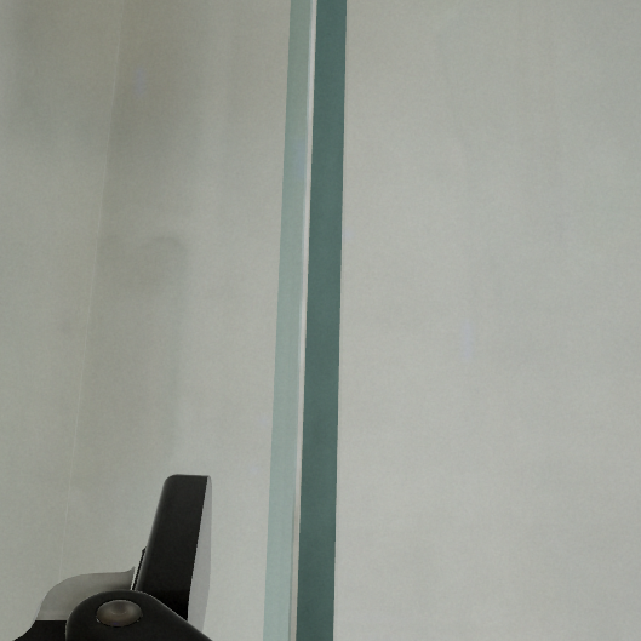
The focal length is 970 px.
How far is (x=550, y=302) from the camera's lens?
1.197 meters

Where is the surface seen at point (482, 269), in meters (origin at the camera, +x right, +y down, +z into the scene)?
(0.208, -0.065, 1.239)

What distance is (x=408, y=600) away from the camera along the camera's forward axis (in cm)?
113.8

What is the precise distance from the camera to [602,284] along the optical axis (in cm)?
118.3

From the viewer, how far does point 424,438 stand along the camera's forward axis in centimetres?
119.3

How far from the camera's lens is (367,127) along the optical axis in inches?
53.57

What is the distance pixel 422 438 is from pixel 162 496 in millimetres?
1068

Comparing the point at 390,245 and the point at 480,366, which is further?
the point at 390,245

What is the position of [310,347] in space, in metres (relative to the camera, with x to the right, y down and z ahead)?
(-0.002, 0.004, 0.157)

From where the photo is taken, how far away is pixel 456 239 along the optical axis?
1264 millimetres

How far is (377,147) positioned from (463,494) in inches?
19.55

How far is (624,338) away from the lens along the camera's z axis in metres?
1.154

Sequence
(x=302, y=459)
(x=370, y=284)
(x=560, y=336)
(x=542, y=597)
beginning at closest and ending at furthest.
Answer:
(x=302, y=459) < (x=542, y=597) < (x=560, y=336) < (x=370, y=284)

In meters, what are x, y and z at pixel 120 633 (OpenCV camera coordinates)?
(-0.022, 0.034, 0.105)

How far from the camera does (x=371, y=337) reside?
125.8cm

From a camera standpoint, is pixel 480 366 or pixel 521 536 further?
pixel 480 366

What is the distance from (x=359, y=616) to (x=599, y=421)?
0.365 m

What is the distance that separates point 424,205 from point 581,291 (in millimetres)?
240

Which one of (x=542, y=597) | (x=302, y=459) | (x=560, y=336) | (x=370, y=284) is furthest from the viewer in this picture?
(x=370, y=284)

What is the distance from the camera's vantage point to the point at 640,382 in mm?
1132

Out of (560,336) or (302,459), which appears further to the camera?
(560,336)

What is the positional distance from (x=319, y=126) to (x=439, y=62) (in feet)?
4.078

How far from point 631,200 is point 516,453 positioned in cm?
34.8
